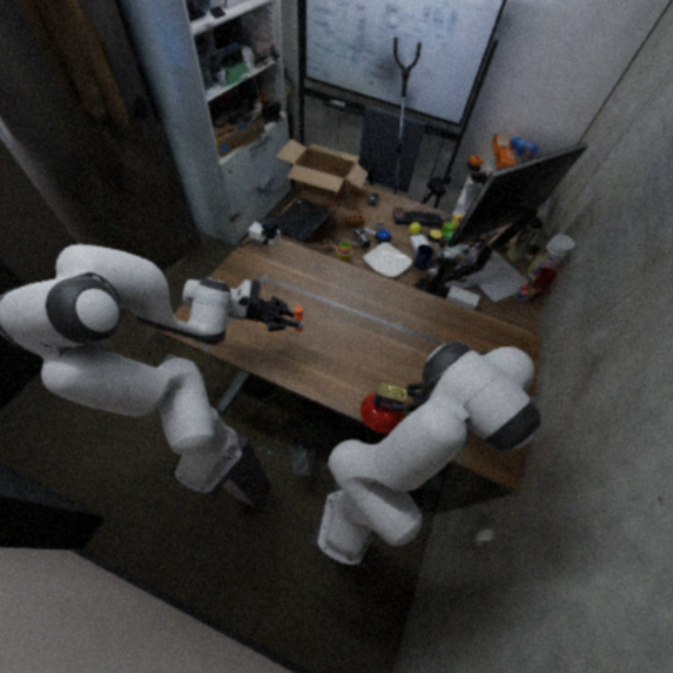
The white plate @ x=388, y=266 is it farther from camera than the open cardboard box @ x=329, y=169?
no
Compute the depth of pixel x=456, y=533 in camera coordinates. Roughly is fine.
approx. 5 ft
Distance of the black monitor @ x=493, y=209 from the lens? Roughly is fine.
approx. 5 ft
